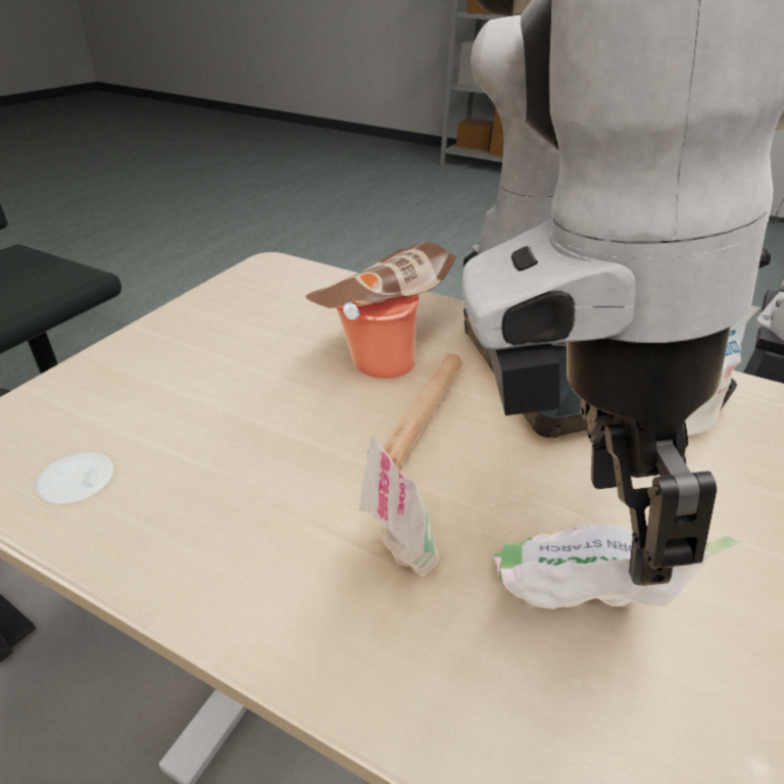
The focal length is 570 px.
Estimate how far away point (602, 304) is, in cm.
24.2
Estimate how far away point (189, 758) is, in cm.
103.6
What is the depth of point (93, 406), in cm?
71.2
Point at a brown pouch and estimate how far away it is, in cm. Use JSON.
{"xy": [396, 281], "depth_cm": 73.1}
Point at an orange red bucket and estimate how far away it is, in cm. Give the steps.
Location: (381, 343)
Edges: (348, 344), (415, 343)
Size in the image = √((415 − 348)² + (344 − 343)²) = 67 px
Physical size ≈ 9.0 cm
Distance from the camera = focal length × physical size ÷ size in the image = 570 × 9.0 ÷ 67 = 76.6 cm
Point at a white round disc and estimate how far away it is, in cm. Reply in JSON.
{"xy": [83, 473], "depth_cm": 61.8}
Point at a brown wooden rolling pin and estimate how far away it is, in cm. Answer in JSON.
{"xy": [400, 441], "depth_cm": 64.0}
